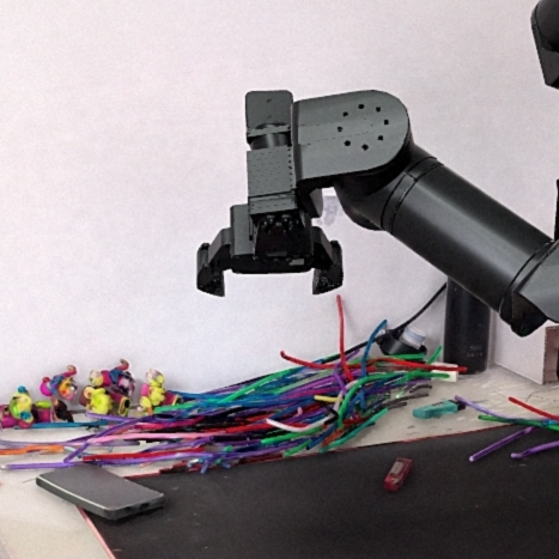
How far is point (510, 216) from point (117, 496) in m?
0.56

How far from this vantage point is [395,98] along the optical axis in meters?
1.02

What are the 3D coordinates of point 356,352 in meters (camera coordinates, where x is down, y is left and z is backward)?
(0.105, -0.110, -1.758)

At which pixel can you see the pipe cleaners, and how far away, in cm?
(311, 429), 152.4 cm

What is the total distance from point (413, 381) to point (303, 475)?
325mm

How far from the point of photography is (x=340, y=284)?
127.3 centimetres

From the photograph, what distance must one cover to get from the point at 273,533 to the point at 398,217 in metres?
0.41

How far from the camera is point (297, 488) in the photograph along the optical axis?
1383 millimetres

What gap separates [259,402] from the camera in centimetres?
156.5

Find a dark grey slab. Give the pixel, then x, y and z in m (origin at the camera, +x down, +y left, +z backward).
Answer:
(91,481), at (0.229, 0.213, -1.372)

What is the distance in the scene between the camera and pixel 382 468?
1.44m

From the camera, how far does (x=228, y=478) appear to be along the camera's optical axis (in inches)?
55.71

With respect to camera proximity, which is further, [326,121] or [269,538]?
[269,538]

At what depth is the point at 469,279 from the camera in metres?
1.01

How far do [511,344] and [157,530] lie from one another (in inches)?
30.25

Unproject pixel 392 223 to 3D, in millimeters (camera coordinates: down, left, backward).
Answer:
(-48, -95, -1042)

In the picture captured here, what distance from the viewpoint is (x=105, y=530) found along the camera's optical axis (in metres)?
1.27

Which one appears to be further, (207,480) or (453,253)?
(207,480)

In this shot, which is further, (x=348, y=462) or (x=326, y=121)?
(x=348, y=462)
